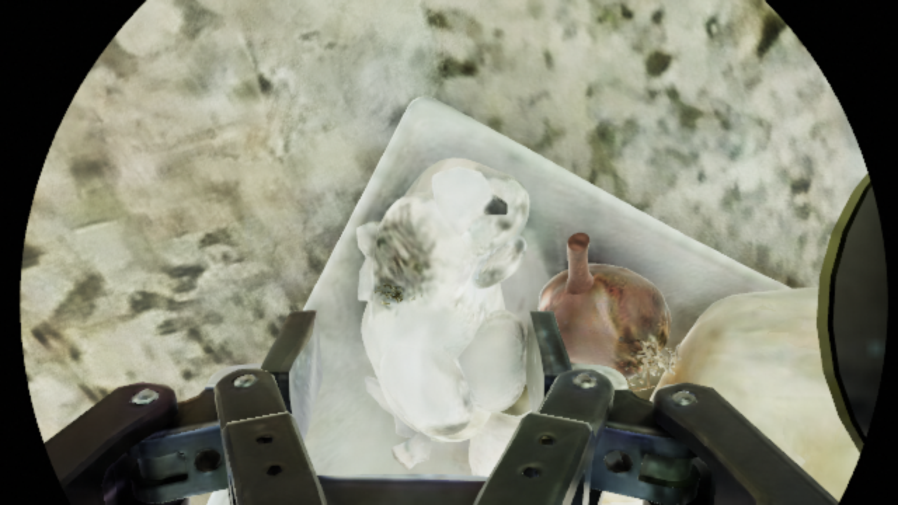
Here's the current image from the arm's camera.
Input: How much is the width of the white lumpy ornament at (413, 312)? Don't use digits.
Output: Four centimetres
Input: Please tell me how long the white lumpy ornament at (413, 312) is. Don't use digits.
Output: Seven centimetres
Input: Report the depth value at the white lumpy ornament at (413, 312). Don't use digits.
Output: Eighteen centimetres
